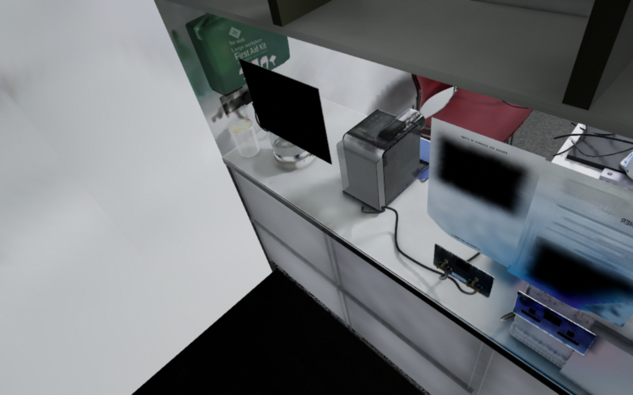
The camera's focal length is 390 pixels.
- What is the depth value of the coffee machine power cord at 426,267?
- Approx. 1.13 metres
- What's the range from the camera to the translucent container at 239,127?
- Approx. 1.61 metres
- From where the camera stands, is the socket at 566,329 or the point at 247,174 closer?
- The socket at 566,329
